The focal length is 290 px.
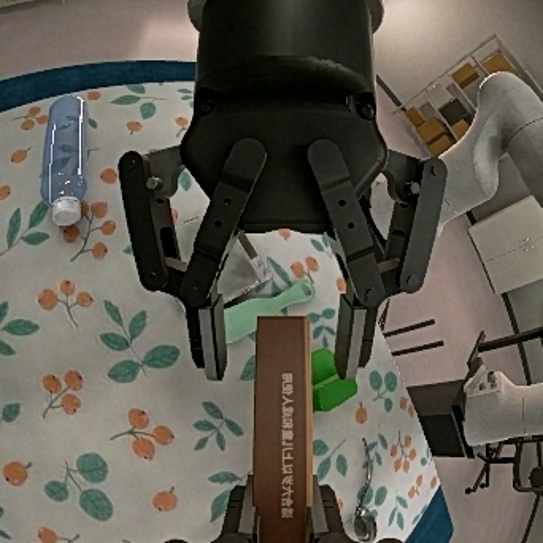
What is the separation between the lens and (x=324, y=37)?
0.07 m

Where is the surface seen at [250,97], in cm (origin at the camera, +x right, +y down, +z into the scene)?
(-0.8, -6.5, 9.5)

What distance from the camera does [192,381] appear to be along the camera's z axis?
0.898ft

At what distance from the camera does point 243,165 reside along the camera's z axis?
0.10 metres

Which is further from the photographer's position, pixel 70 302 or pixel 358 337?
pixel 70 302

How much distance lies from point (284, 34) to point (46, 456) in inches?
13.24

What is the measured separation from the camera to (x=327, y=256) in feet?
1.43

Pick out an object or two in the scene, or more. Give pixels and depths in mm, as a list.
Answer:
- silver metal spoon [369, 529]: 270 mm
- blue plastic water bottle [69, 172]: 231 mm
- light green brush [242, 324]: 301 mm

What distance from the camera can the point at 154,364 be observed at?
262 mm

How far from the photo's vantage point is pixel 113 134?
0.33 meters

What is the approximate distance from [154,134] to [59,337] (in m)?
0.29

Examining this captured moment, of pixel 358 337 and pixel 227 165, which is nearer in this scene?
pixel 227 165

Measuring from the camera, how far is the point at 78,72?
1.094 ft

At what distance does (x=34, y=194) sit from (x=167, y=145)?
0.19m

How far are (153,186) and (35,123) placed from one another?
370 mm

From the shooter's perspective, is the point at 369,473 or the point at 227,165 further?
the point at 369,473

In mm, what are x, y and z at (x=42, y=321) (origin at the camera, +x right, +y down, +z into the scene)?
(-224, 43, 218)

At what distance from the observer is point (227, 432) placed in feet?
0.88
